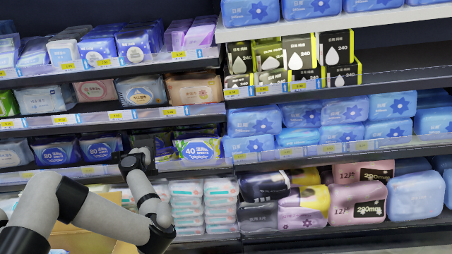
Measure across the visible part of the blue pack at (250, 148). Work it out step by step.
Actual size ≈ 17.3 cm
Opposite edges: (224, 147), (273, 150)
Apparent size = sqrt((273 - 224)^2 + (150 - 147)^2) = 49 px
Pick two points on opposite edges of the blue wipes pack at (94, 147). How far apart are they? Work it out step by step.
Actual size ≈ 16.8 cm
Opposite edges: (79, 150), (122, 144)
Apparent size = sqrt((122 - 79)^2 + (150 - 144)^2) = 43 px
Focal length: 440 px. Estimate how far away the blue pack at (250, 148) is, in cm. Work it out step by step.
Depth = focal length * actual size / apparent size = 440 * 17.3 / 49 = 155.3 cm
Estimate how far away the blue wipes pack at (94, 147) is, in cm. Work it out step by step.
Depth = focal length * actual size / apparent size = 440 * 16.8 / 43 = 171.9 cm
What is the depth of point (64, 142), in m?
1.657
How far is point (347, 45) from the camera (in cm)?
134.2
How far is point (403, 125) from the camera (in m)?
1.470
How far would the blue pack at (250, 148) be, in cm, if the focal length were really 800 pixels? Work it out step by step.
Depth = focal length * actual size / apparent size = 800 * 17.3 / 49 = 282.4 cm
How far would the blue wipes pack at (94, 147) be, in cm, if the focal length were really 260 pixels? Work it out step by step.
Depth = focal length * actual size / apparent size = 260 * 16.8 / 43 = 101.6 cm
